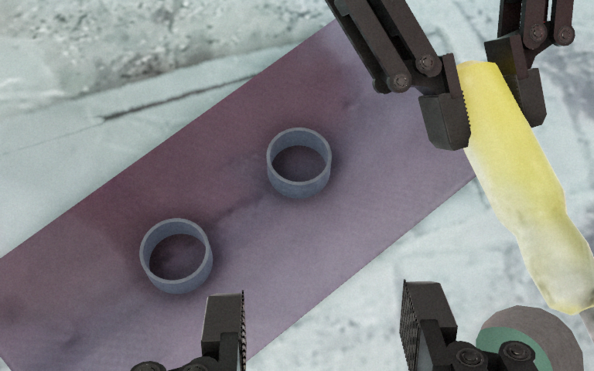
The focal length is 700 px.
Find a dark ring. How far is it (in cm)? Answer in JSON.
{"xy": [151, 235], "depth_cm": 30.2}
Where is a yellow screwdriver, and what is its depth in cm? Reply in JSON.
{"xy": [537, 234], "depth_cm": 21.1}
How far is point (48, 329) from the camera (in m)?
0.297
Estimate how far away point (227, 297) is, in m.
0.165
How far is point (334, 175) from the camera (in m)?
0.330
